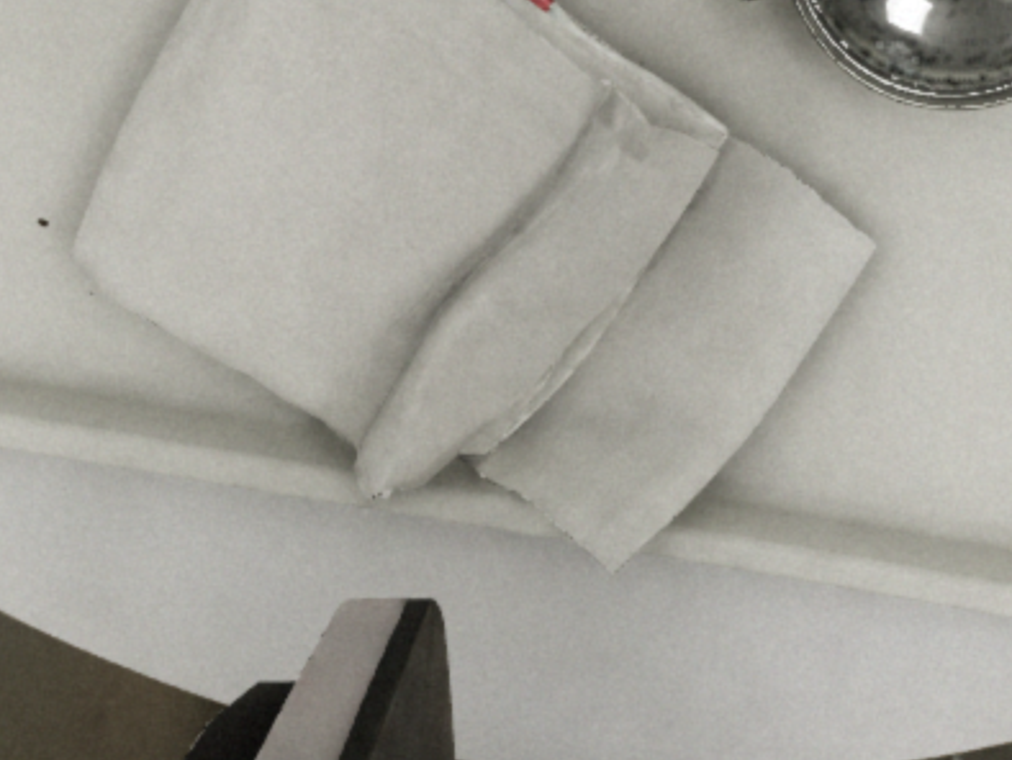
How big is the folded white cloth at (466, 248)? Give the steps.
True size ≈ 20.5 cm
Edges: (174, 28), (735, 451)
Size in the image = √((735 − 174)² + (451 − 28)²) = 703 px
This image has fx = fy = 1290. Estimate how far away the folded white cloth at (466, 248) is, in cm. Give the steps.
Depth = focal length × true size / size in the image = 1290 × 20.5 / 703 = 37.6 cm
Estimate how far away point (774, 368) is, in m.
0.408
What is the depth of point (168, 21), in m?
0.381
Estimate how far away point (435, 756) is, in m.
0.094
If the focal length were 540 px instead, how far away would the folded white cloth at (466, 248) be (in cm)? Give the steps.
Depth = focal length × true size / size in the image = 540 × 20.5 / 703 = 15.7 cm
